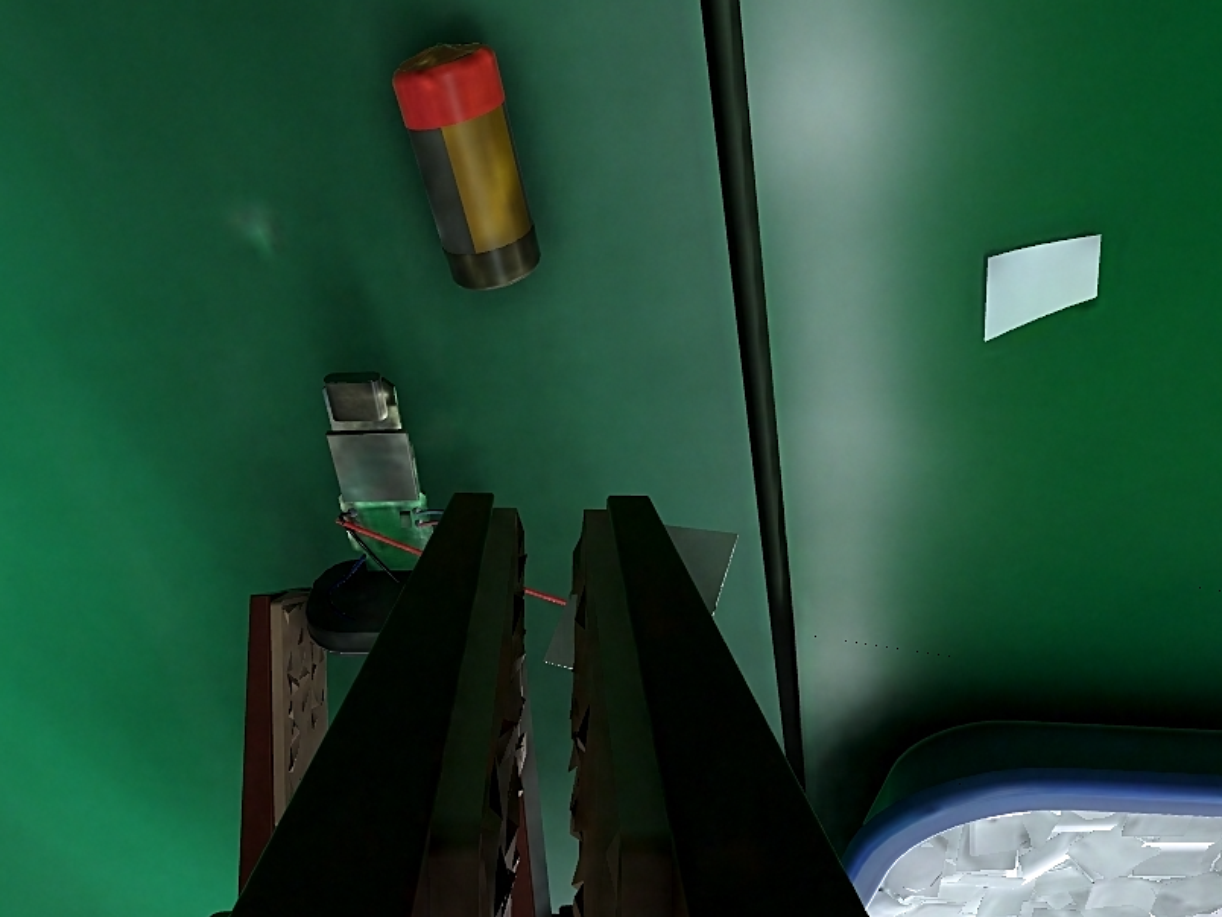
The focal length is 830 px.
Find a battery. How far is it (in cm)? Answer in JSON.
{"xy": [440, 110], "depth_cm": 12.0}
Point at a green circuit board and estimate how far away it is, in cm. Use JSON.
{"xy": [353, 406], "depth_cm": 13.1}
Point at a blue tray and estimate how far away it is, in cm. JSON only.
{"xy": [1051, 779], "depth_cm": 18.3}
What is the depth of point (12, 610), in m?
0.213
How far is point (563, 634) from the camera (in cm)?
8.8
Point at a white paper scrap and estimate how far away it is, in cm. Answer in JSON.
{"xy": [1037, 282], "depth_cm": 14.6}
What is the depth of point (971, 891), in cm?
25.3
